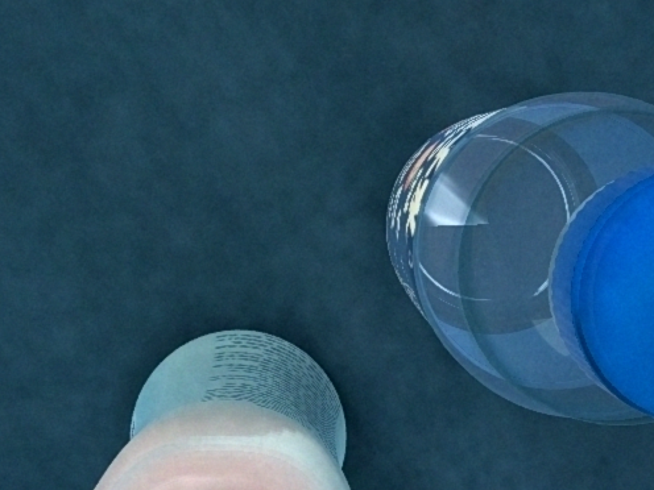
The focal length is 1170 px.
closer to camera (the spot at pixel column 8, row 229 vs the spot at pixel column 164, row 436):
the spot at pixel column 164, row 436
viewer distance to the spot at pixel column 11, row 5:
14.6 inches
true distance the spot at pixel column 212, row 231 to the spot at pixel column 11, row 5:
3.7 inches
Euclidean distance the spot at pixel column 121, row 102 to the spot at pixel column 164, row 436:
6.2 inches
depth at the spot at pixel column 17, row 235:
14.8 inches
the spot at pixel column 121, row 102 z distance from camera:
14.7 inches
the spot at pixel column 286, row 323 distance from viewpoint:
14.9 inches
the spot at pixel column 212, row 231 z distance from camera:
14.8 inches
